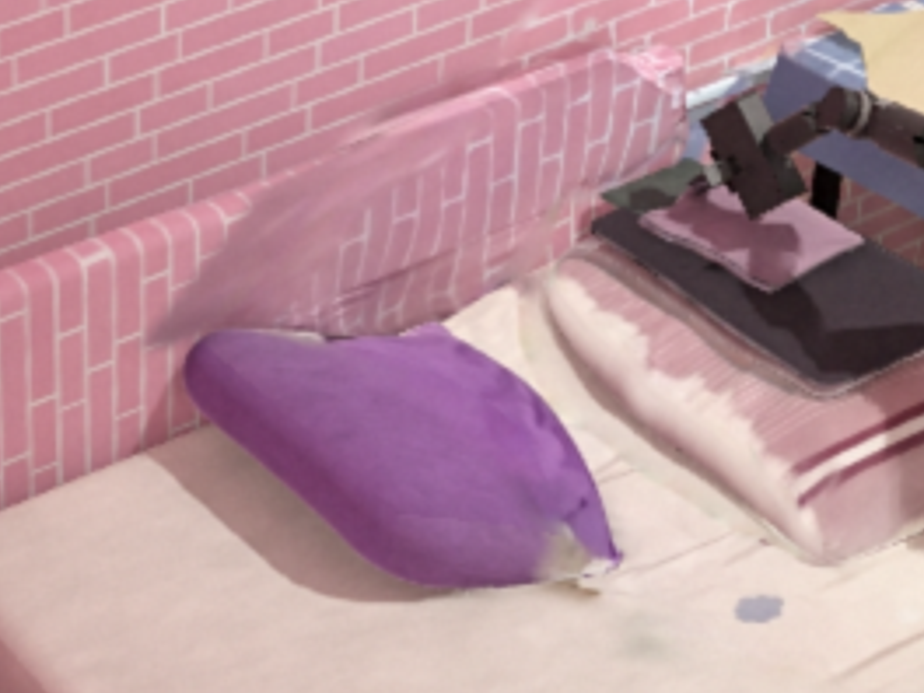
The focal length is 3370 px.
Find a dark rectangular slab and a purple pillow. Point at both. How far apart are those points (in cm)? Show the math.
Dark rectangular slab: at (848, 344), depth ~ 445.8 cm
Purple pillow: at (414, 474), depth ~ 426.0 cm
Gap in the image plane ~ 61.7 cm
Depth gap = 445.8 - 426.0 = 19.8 cm
Total distance = sqrt(gap in the image plane**2 + depth gap**2) = sqrt(61.7**2 + 19.8**2) = 64.8 cm
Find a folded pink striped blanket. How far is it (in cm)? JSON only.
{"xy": [635, 334], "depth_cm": 455.3}
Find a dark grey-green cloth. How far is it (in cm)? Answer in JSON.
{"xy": [638, 197], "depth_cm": 475.5}
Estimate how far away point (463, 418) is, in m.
4.361
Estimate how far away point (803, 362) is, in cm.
442.5
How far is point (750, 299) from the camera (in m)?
4.545
